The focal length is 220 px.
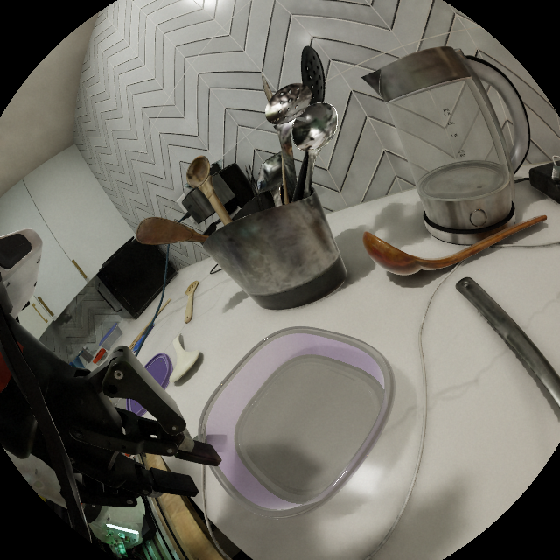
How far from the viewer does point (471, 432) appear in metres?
0.089

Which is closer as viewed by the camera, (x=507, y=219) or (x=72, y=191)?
(x=507, y=219)

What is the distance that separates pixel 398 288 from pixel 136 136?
103.8 centimetres

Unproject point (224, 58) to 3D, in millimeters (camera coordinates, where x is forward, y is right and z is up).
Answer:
(348, -139, 556)

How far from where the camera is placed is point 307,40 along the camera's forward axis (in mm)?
266

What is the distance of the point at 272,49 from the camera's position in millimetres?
305

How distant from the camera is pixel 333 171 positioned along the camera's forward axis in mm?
481

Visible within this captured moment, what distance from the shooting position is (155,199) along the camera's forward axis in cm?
90.4

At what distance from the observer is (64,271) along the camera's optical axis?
0.905 metres

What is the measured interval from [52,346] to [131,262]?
39.85 inches

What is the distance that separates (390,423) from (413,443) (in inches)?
1.05

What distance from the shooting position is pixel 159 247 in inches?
48.23

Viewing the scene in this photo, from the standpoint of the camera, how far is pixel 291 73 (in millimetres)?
341

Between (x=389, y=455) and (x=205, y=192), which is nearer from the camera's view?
(x=389, y=455)

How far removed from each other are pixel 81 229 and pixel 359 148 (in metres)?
1.554

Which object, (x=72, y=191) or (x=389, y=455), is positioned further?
(x=72, y=191)

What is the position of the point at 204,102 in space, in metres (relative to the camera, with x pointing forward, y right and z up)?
(0.468, -0.215, 0.503)

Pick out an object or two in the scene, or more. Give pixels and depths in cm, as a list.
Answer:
- steel slotted spoon (287, 146): 24.0 cm
- steel utensil holder (253, 245): 27.1 cm
- glass kettle (425, 107): 14.7 cm
- purple container (349, 412): 16.3 cm
